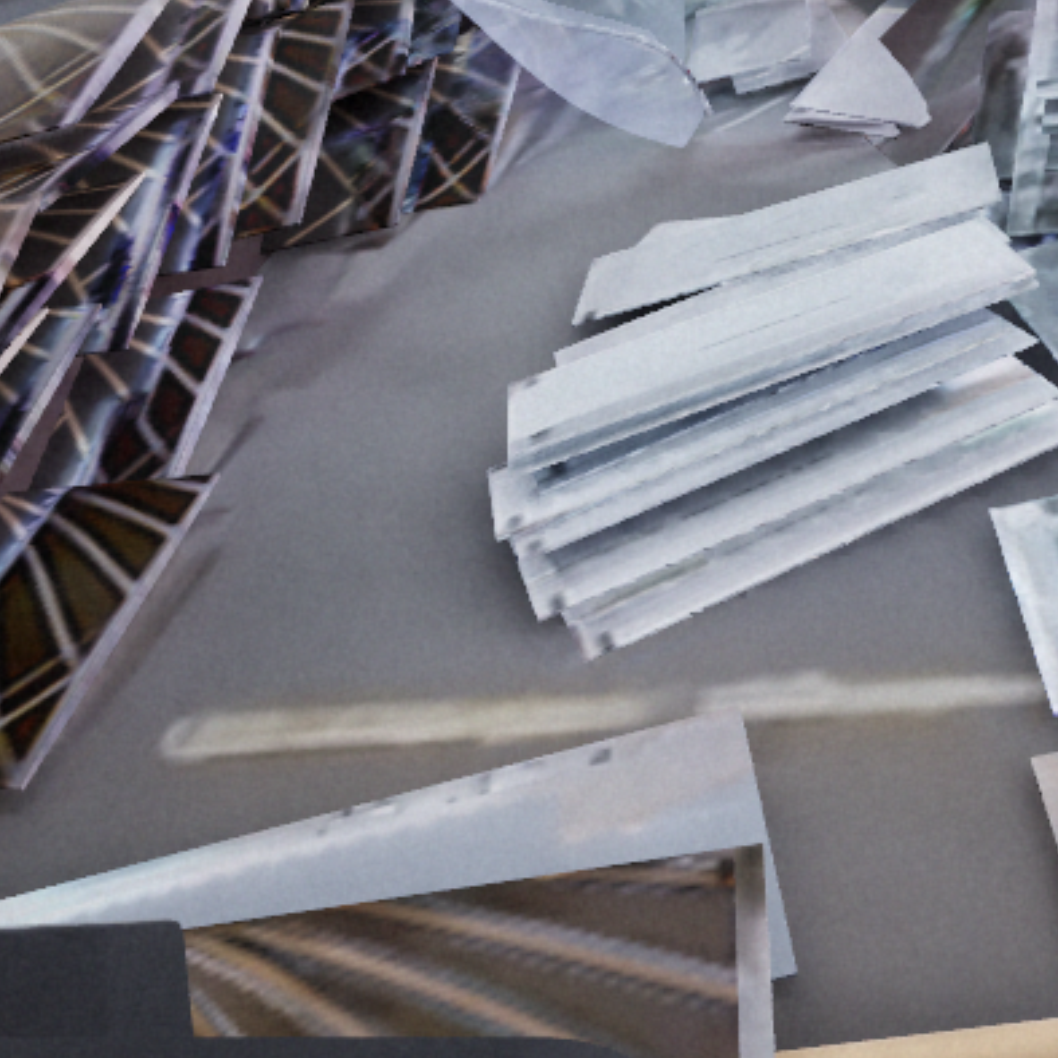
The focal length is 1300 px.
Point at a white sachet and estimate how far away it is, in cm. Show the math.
Position in the image: (691, 264)
Edge pixels: (583, 290), (995, 172)
Size in pixels = √((995 - 583)² + (290 - 172)²) = 429 px
True size ≈ 9.4 cm
Depth = focal length × true size / size in pixels = 1300 × 9.4 / 429 = 28.5 cm
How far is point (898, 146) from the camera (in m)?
0.322
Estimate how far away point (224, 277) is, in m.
0.357
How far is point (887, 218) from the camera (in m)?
0.270
